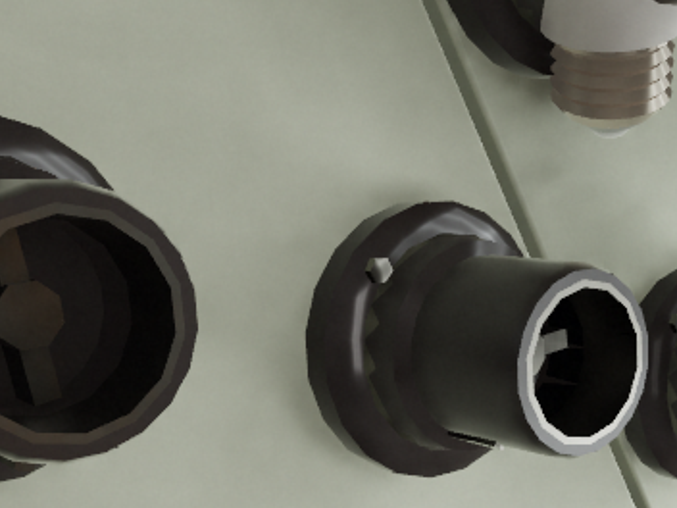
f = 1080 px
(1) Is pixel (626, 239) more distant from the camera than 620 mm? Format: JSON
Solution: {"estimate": false}
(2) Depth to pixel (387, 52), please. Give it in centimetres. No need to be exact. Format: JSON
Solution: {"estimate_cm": 23}
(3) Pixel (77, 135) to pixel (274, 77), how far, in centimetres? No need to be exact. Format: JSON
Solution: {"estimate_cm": 4}
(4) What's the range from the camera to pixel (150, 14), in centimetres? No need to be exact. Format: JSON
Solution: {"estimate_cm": 20}
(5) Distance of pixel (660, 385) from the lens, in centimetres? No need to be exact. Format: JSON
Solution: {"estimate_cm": 27}
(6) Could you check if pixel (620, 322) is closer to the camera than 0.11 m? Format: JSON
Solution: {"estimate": false}
